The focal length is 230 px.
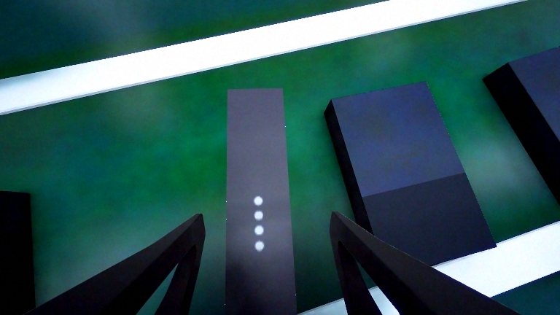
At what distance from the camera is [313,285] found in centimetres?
21.8

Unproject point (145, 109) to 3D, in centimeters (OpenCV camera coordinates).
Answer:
(-15.0, -5.3, 25.3)

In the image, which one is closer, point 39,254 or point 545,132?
point 39,254

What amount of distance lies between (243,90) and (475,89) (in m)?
0.300

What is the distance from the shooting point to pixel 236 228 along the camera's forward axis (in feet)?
0.394

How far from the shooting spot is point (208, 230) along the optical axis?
0.740ft

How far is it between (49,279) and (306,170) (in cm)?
26.2

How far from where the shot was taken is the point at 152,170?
0.778ft

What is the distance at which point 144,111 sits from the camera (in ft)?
0.829

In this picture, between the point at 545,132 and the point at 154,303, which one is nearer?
the point at 154,303

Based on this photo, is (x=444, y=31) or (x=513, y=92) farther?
(x=444, y=31)

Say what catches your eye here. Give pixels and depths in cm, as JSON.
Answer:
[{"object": "dark navy box", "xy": [386, 178], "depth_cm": 21.3}, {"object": "dark grey box", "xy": [268, 241], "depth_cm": 11.9}]

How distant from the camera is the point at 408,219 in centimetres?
20.5

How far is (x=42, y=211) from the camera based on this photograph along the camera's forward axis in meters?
0.223

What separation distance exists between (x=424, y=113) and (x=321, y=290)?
0.670 feet

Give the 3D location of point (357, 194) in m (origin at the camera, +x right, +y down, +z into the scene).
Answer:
(0.074, 0.035, 0.215)

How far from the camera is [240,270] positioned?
11.5 cm

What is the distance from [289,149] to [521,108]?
26.4cm
